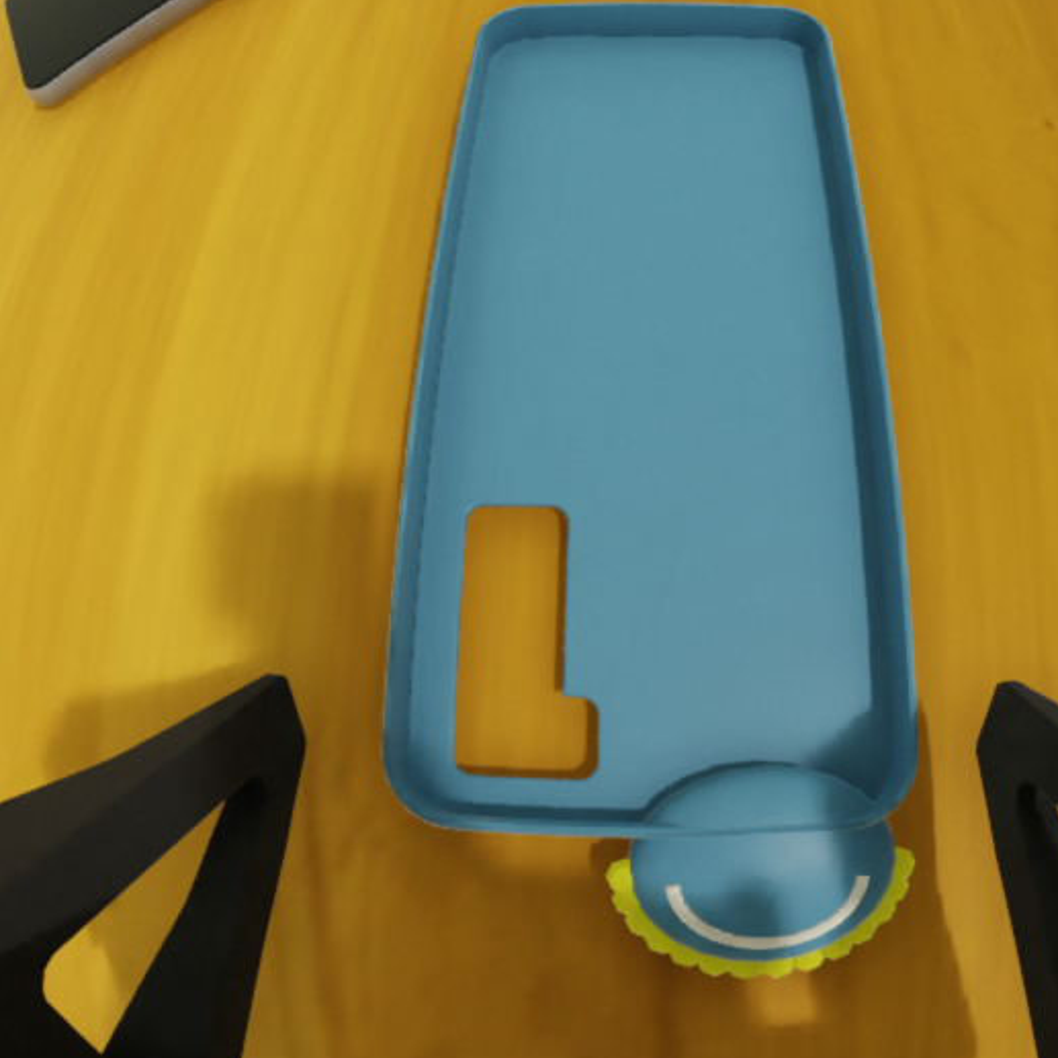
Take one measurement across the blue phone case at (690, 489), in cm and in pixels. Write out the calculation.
Real span ~ 8.1 cm
Edges: (403, 477), (900, 498)
Span in the image = sqrt((900 - 403)**2 + (498 - 477)**2) = 497 px
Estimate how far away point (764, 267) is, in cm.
15.1
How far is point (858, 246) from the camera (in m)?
0.145
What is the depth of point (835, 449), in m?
0.137
